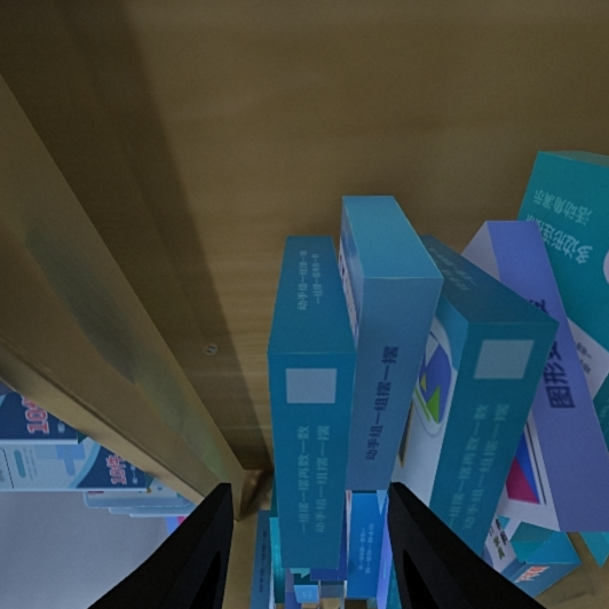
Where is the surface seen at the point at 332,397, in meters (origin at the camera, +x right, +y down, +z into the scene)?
(0.009, 0.029, 0.109)

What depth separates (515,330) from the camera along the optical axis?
0.332 feet

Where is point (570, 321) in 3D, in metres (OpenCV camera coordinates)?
(0.103, 0.007, 0.135)

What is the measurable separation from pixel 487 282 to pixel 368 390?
0.201 feet

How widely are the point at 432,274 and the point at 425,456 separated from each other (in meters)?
0.073

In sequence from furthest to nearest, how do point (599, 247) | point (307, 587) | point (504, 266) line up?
point (307, 587) → point (504, 266) → point (599, 247)

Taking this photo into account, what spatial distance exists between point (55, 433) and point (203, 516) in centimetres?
20.7

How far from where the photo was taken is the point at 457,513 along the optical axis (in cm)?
13.2

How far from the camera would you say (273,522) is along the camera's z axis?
0.445m

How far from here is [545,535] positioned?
0.170m

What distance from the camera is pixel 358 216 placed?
15.5 centimetres

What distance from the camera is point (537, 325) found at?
101 mm

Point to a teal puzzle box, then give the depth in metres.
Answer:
[308,439], 0.117 metres

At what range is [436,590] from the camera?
6.1cm

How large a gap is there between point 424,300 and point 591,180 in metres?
0.077

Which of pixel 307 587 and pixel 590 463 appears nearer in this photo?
pixel 590 463

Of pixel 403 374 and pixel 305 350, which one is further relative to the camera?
pixel 403 374

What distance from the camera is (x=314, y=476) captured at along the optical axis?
0.126 m
